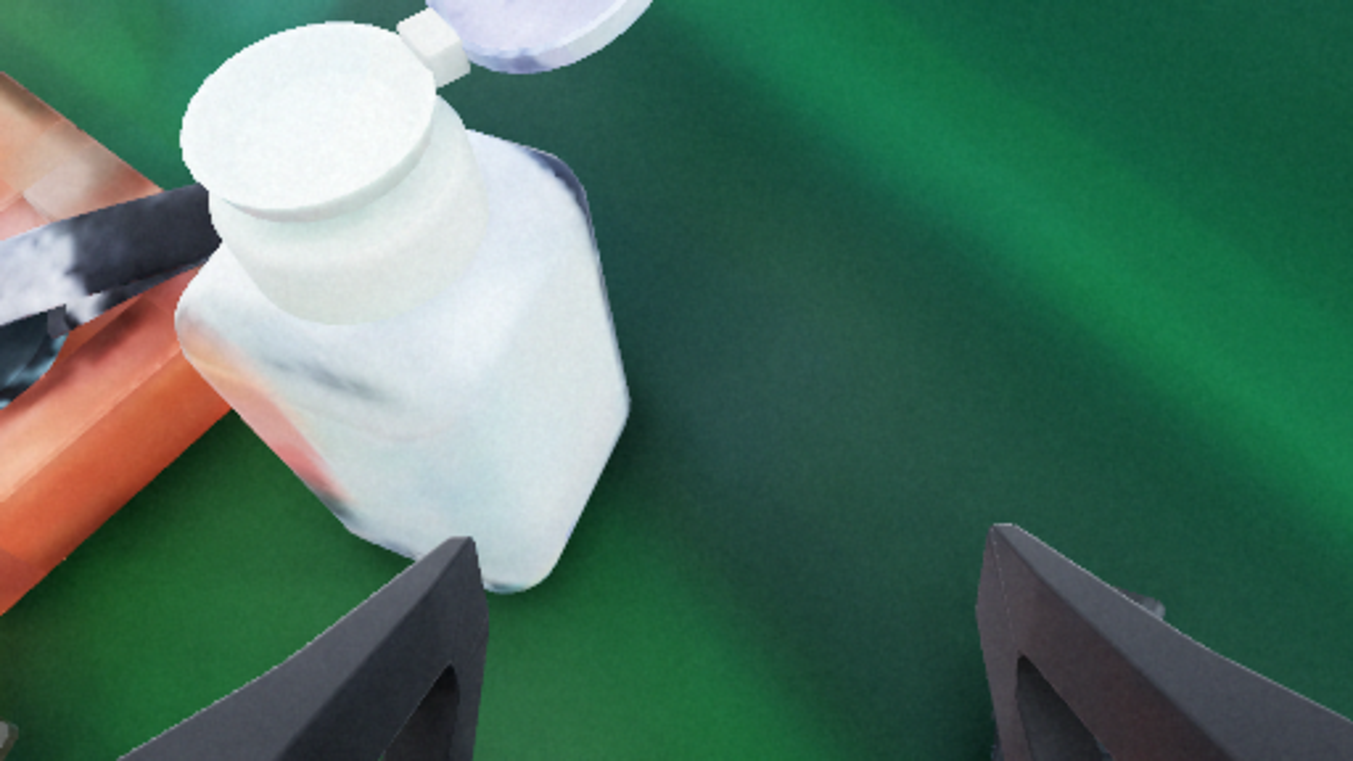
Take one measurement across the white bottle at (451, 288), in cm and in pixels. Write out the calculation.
True size ≈ 7.2 cm
Edge pixels: (198, 274), (607, 298)
Size in the image = √((607 − 198)² + (298 − 274)²) = 410 px
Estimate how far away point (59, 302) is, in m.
0.22
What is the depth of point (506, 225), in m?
0.16
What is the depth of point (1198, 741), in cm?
6.6
